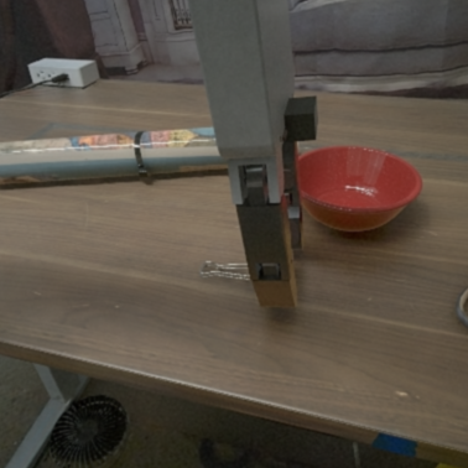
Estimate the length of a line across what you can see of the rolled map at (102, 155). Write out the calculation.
Real span ~ 6.0 cm
Endpoints: (101, 135), (104, 176)
Span in pixels = sqrt((104 - 101)**2 + (176 - 135)**2) = 41 px
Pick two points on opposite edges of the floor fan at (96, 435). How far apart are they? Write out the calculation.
Real span ~ 21.0 cm
Endpoints: (51, 435), (128, 435)
Span in pixels = 128 - 51 = 77 px
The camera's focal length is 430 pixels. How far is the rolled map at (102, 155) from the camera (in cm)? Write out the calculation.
Depth = focal length * real span / span in pixels = 430 * 6.0 / 41 = 62.9 cm
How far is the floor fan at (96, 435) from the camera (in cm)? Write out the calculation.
Depth = focal length * real span / span in pixels = 430 * 21.0 / 77 = 117.3 cm
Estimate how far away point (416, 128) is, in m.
0.764
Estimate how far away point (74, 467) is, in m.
1.087
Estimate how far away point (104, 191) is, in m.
0.620
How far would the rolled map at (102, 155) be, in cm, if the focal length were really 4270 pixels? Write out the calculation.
Depth = focal length * real span / span in pixels = 4270 * 6.0 / 41 = 624.9 cm
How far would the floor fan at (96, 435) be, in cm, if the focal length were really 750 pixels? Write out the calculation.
Depth = focal length * real span / span in pixels = 750 * 21.0 / 77 = 204.5 cm
